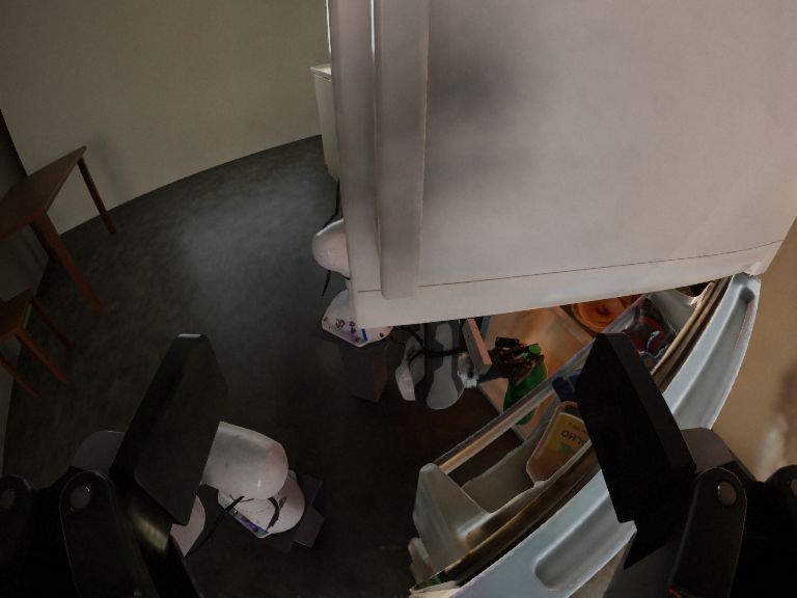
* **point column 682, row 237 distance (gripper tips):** 0.309 metres
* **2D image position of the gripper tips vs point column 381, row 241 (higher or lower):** lower
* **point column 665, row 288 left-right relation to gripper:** right
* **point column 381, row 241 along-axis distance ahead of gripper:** 0.088 metres
